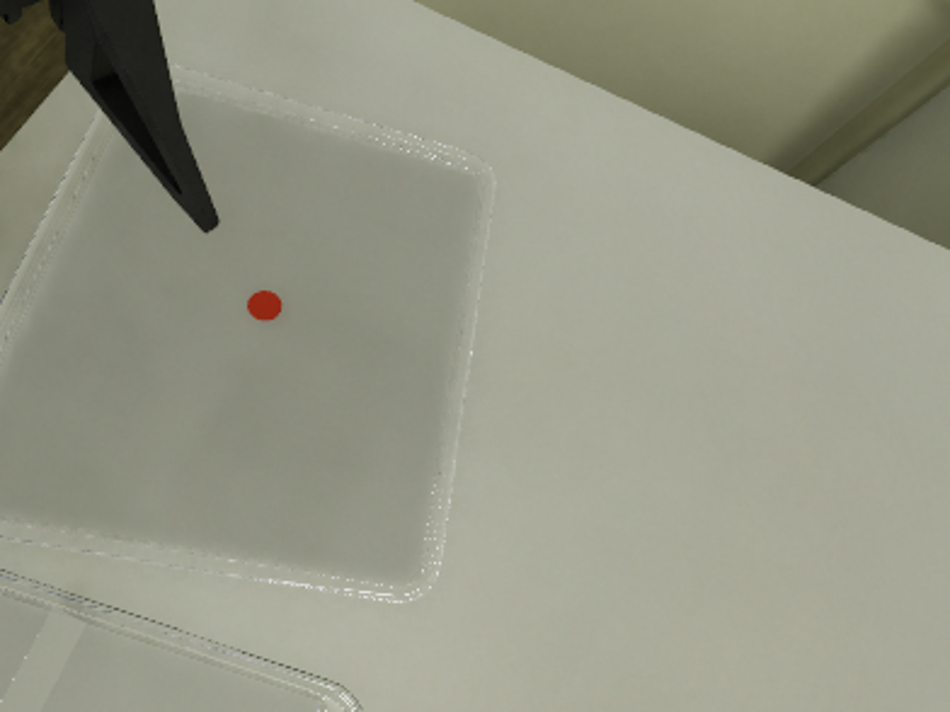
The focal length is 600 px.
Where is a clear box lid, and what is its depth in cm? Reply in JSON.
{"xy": [350, 359], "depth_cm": 35.4}
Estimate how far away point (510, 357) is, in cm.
38.2
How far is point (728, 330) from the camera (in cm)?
43.2
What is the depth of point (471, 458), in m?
0.352
